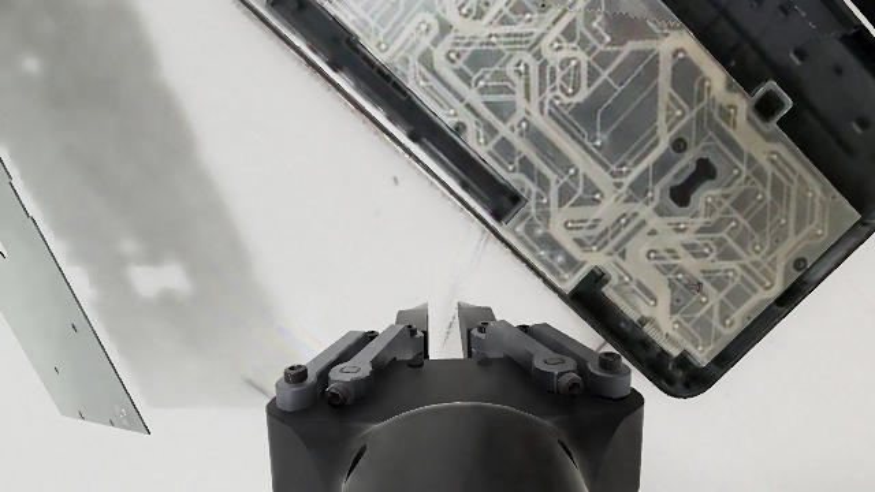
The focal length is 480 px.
To center the keyboard circuit membrane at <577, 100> on the tool axis, the gripper moves 6.7 cm right and 10.0 cm up.
Along the gripper's pointing direction, the keyboard circuit membrane lies ahead of the fingertips by 1.9 cm.
Ignoring sideways offset, the black keyboard casing at <820, 88> is ahead of the fingertips along the gripper's axis by 2.4 cm.
The arm brings its fingertips to the spot at <848, 111> by translating the gripper 20.9 cm right, 9.6 cm up and 2.5 cm forward.
Aiming the end effector at the black keyboard casing at <820, 88> requires, in the camera image, a move up.
